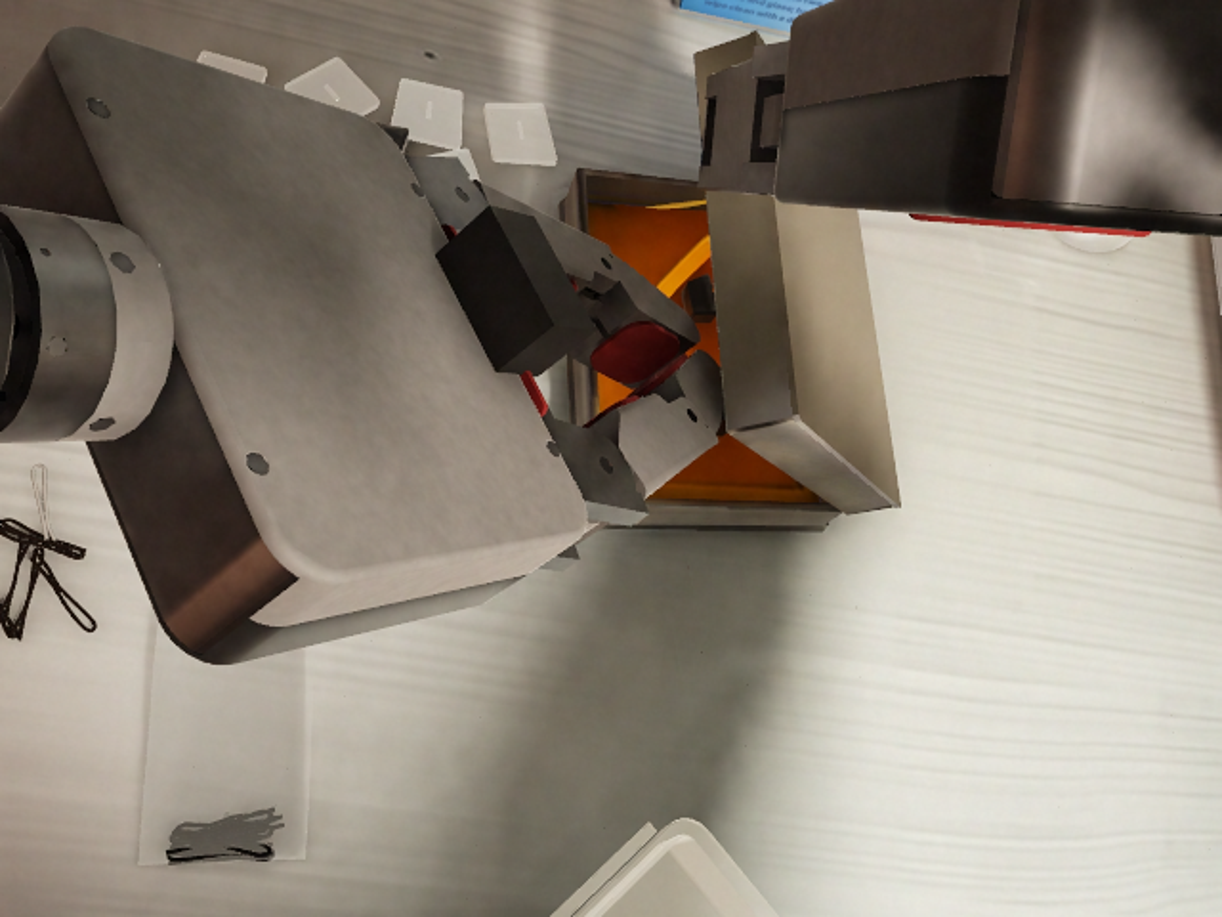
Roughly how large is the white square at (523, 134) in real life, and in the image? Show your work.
Real size: about 3.3 cm
Endpoints: (488, 134), (551, 134)
Size in pixels = 551 - 488 = 63 px
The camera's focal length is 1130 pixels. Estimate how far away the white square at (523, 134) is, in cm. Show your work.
Distance = focal length * real size / size in pixels = 1130 * 3.3 / 63 = 59.2 cm
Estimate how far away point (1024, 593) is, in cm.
56.5
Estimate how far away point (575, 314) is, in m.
0.316
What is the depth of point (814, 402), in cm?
43.4
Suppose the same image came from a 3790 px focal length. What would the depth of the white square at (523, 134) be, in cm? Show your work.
Distance = focal length * real size / size in pixels = 3790 * 3.3 / 63 = 198.5 cm
